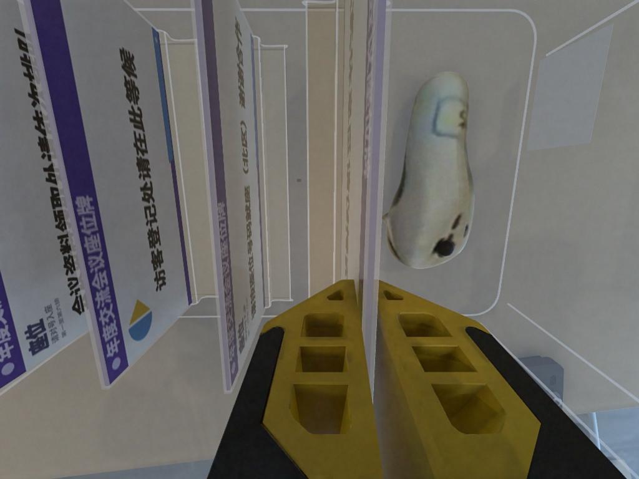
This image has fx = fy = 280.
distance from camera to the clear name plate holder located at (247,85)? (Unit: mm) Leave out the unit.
176

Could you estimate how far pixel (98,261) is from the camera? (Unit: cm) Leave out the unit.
13.5

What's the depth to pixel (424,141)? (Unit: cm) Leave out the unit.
18.8

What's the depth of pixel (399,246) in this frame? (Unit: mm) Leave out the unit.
198

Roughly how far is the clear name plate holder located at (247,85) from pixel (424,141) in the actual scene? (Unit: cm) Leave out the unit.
12.1

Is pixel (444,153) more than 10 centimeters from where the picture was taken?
Yes

